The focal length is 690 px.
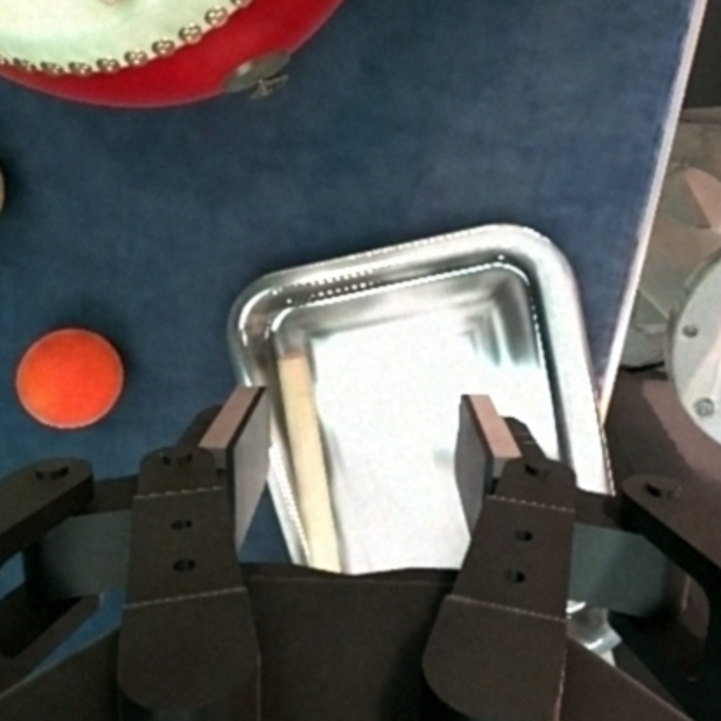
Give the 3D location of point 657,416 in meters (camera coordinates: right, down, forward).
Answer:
(0.370, 0.069, 0.857)

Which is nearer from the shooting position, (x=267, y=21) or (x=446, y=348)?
(x=267, y=21)

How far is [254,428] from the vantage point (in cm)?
14.2

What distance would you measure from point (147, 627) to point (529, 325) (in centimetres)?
32.1

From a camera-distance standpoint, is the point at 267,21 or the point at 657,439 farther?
the point at 657,439

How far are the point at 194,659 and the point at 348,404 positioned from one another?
33.4 centimetres

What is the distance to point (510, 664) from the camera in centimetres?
6.2

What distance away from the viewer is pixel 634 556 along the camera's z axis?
10.8 cm

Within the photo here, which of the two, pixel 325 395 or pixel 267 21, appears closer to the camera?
pixel 267 21

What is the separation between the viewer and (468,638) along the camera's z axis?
65 millimetres

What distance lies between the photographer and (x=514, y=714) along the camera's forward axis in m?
0.057

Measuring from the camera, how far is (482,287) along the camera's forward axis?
36.1 cm

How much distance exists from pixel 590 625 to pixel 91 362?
319 mm

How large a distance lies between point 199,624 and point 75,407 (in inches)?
13.09

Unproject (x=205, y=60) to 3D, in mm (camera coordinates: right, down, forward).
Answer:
(-59, -114, 257)

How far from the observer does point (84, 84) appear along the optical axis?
266 mm

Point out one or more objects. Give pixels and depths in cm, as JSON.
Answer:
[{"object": "wooden drumstick", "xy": [304, 423], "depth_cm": 38.4}, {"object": "orange ball", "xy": [75, 362], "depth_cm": 36.8}]

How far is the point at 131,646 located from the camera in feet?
0.208
